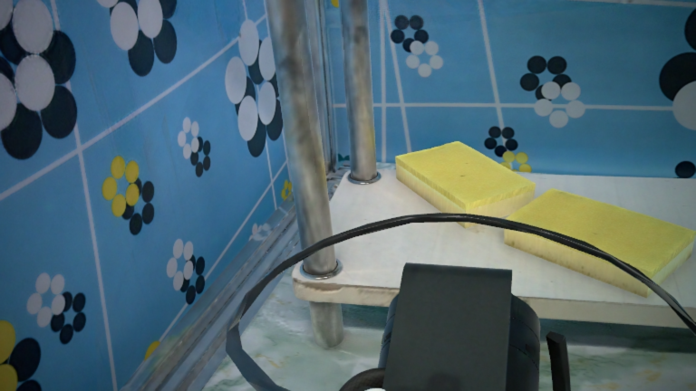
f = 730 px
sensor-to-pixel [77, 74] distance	0.50 metres
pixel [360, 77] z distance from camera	0.62 metres
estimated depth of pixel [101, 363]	0.55 metres
